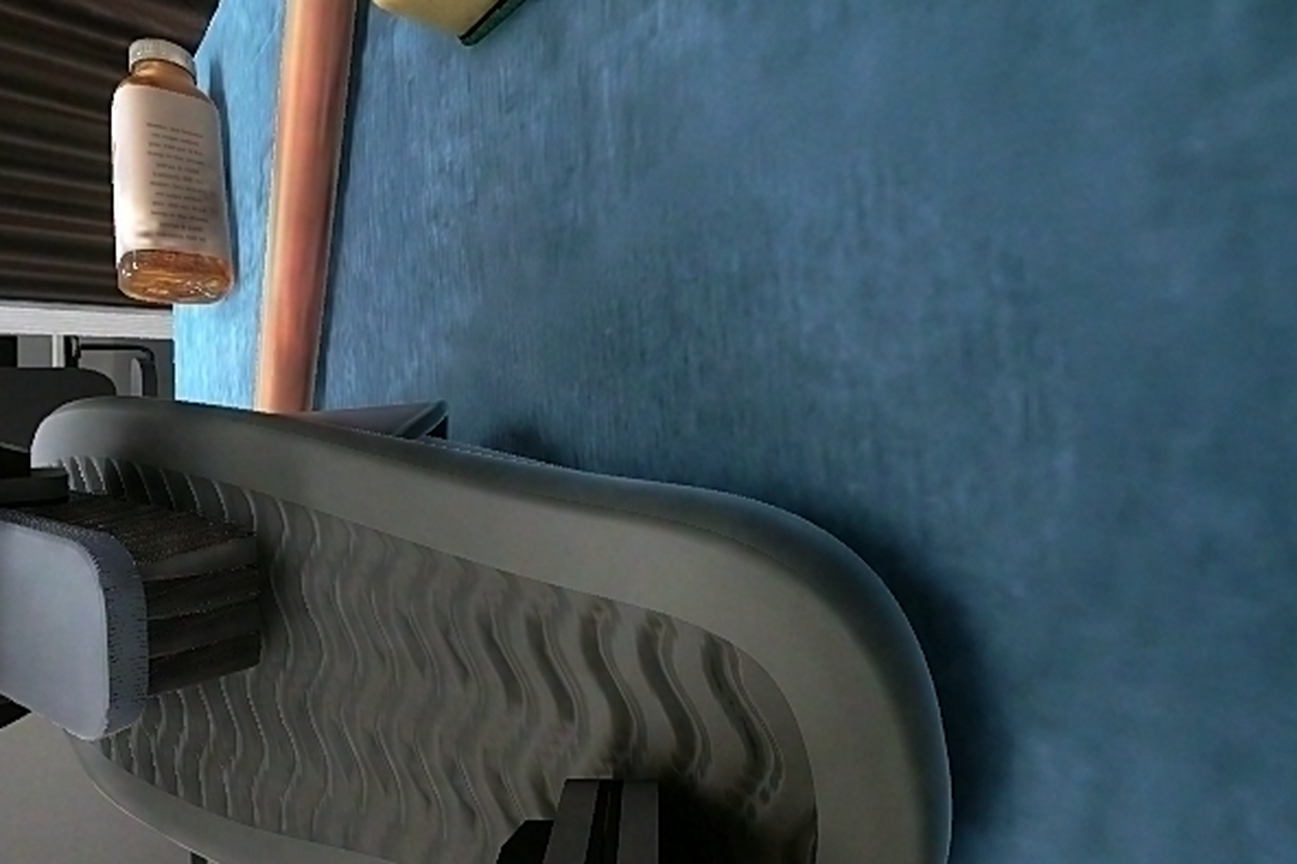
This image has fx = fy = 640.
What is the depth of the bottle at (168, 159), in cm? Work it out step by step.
Physical span ≈ 16.9 cm
Edges: (164, 61), (176, 303)
Apparent span = √((176 - 164)² + (303 - 61)²) = 242 px
Depth = focal length × physical span / apparent span = 640 × 16.9 / 242 = 44.7 cm
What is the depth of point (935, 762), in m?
0.083
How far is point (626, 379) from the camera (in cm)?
15.2
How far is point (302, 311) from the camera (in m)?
0.293
